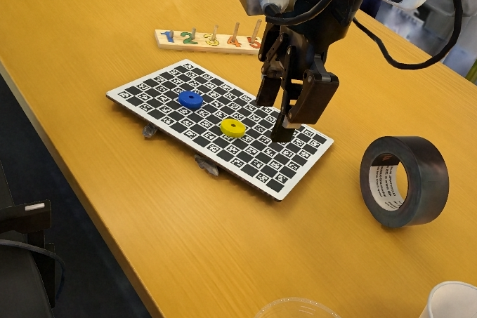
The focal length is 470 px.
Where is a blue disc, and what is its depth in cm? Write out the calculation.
Position in the image: (194, 100)
Edges: (178, 100), (202, 100)
Apparent span = 202 - 178 = 24 px
Physical span: about 3.7 cm
Distance = focal length * physical span / apparent span = 470 * 3.7 / 24 = 72.5 cm
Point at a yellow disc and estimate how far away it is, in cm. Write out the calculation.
Position in the image: (238, 131)
Edges: (220, 125), (245, 131)
Apparent span = sqrt((245 - 220)^2 + (131 - 125)^2) = 26 px
Physical span: about 3.7 cm
Distance = focal length * physical span / apparent span = 470 * 3.7 / 26 = 66.9 cm
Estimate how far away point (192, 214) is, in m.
0.58
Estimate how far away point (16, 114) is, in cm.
206.8
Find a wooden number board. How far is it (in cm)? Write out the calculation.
Position in the image: (244, 45)
Edges: (155, 36), (256, 36)
Apparent span = 256 - 155 = 101 px
Physical span: about 19.7 cm
Distance = focal length * physical span / apparent span = 470 * 19.7 / 101 = 91.7 cm
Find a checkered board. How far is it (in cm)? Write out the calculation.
Position in the image: (168, 115)
Edges: (134, 80), (304, 174)
Apparent span = sqrt((304 - 134)^2 + (174 - 80)^2) = 194 px
Physical span: about 30.0 cm
Distance = focal length * physical span / apparent span = 470 * 30.0 / 194 = 72.7 cm
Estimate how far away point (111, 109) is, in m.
0.69
